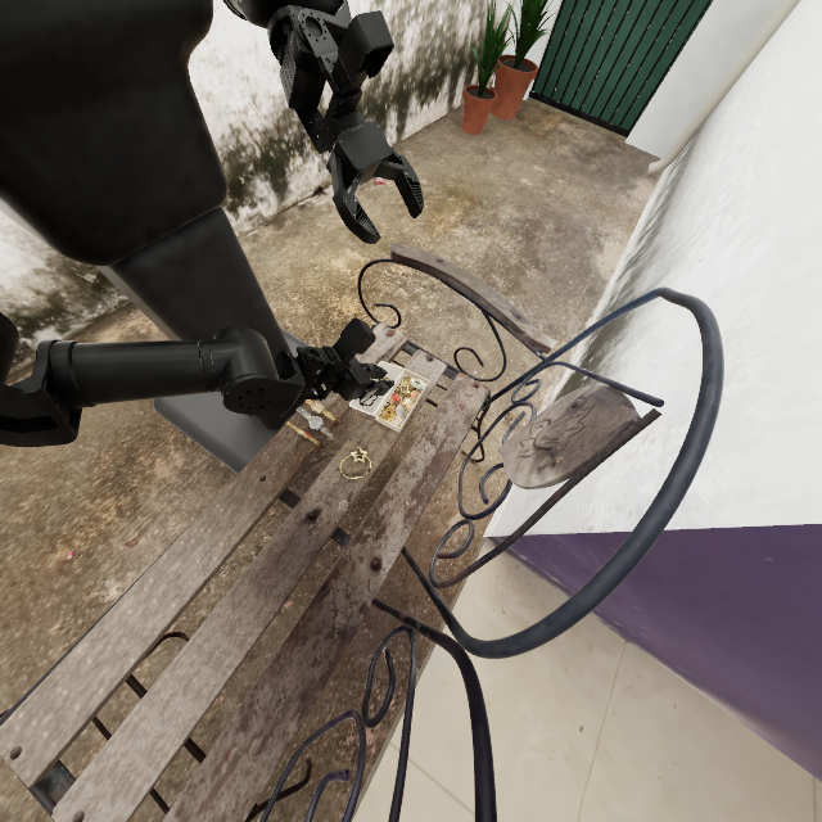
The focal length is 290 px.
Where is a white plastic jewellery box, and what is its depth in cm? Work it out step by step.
Location: (397, 373)
Edges: (375, 417), (403, 370)
Size in pixels = √((403 - 375)² + (417 - 370)²) = 55 px
Real size ≈ 14.3 cm
Distance = focal length · real size / size in pixels = 290 · 14.3 / 55 = 75.4 cm
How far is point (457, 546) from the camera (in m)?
1.035
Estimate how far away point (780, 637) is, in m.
0.427
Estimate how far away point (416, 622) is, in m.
0.377
